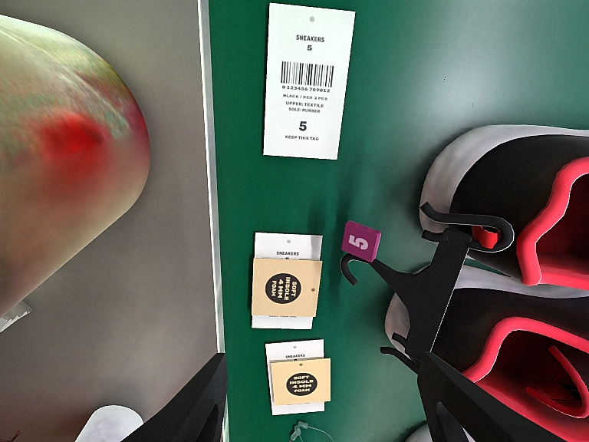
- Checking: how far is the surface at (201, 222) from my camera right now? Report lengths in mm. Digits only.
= 200
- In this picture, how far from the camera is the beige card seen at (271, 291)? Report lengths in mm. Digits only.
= 238
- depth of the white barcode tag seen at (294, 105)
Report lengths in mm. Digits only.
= 193
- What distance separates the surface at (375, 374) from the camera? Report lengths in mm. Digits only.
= 283
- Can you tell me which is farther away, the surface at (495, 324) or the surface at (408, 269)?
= surface at (408, 269)
